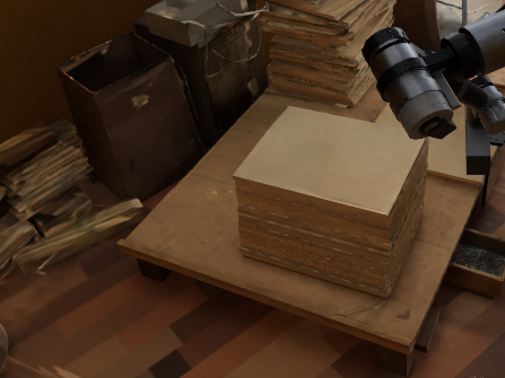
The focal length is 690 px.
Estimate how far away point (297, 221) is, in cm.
132.2
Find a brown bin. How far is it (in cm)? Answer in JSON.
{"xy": [122, 123], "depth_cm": 167.3}
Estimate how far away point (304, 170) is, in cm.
132.7
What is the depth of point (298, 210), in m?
1.306
